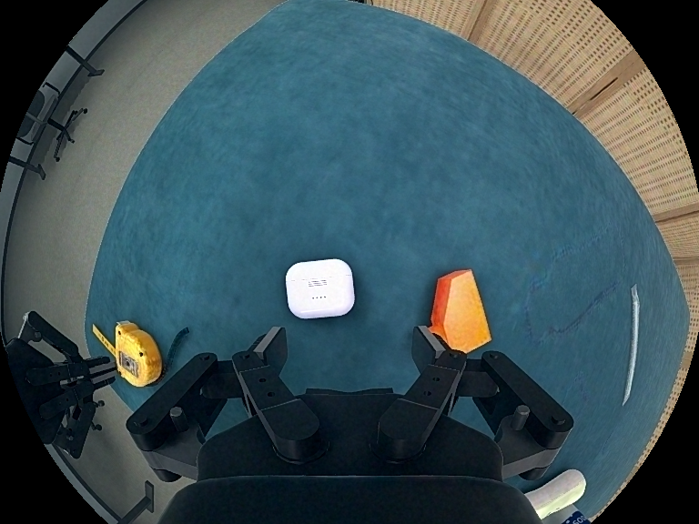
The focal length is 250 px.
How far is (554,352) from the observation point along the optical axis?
19.9 cm

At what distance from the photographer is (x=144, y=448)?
0.038 m

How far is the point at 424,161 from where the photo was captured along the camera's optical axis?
0.215 meters

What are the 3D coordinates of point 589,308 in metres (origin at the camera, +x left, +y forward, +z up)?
(-0.305, 0.201, -0.060)

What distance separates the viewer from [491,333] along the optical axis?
202 millimetres

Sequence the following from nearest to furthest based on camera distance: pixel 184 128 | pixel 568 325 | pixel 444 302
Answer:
pixel 444 302
pixel 568 325
pixel 184 128

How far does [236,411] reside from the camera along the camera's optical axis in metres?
0.199

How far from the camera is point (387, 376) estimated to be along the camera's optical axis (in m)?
0.201

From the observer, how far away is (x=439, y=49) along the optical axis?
9.02 inches

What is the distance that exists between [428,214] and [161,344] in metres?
0.309

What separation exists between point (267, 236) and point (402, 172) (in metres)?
0.138

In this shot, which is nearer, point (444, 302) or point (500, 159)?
point (444, 302)

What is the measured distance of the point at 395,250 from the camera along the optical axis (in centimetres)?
20.9

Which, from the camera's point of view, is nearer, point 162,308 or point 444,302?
point 444,302

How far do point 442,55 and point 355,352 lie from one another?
37.5 centimetres

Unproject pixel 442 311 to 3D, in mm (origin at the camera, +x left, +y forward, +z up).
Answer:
(-73, 180, -39)

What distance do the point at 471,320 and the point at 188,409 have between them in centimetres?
18.8
